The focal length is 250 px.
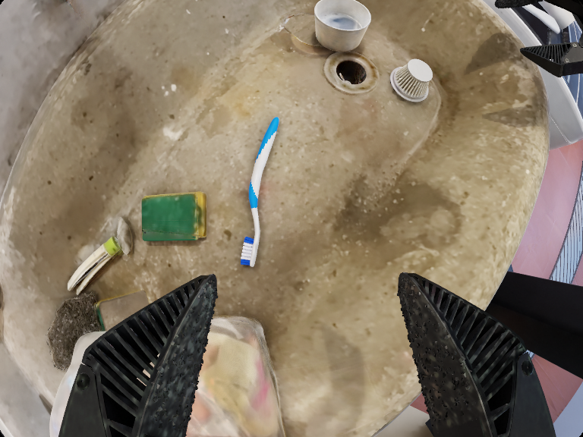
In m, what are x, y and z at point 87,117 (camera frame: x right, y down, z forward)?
(-0.258, -0.128, 0.223)

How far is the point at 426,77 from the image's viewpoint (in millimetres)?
262

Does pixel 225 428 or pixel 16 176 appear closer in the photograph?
pixel 225 428

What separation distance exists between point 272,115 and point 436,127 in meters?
0.232

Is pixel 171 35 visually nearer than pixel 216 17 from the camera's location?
Yes

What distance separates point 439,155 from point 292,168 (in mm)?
195

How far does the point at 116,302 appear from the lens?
0.992ft

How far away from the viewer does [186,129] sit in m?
0.312

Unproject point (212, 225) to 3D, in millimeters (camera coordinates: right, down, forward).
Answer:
(-100, 9, 306)

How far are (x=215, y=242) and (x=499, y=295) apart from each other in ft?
2.651

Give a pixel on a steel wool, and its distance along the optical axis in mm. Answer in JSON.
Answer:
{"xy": [78, 322], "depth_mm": 253}

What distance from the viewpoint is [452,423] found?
43 mm

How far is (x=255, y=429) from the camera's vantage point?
0.158 m

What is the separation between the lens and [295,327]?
0.288 metres

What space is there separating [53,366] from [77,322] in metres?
0.098

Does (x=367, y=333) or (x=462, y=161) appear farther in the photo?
(x=462, y=161)

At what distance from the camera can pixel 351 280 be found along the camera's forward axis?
277mm

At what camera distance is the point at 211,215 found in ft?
1.006
